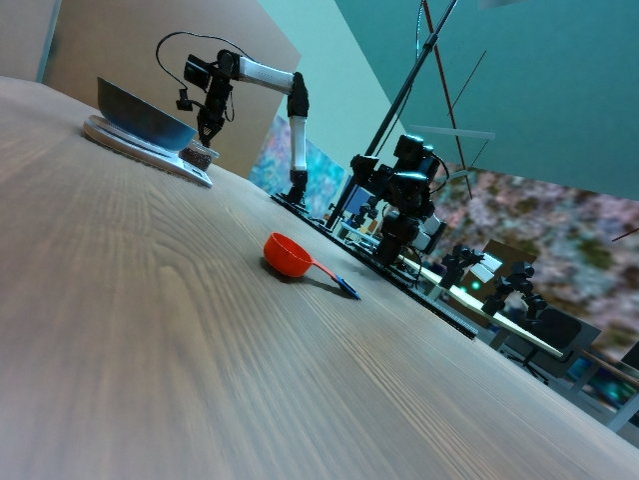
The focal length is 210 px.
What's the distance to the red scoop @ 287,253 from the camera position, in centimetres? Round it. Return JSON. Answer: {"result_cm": 23}
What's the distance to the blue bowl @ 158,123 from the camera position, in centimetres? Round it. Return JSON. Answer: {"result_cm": 40}
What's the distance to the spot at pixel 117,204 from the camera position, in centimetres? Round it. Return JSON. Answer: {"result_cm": 21}
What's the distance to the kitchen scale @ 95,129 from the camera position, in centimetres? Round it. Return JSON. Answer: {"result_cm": 37}
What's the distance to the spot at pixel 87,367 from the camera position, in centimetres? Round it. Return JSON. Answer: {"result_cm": 8}
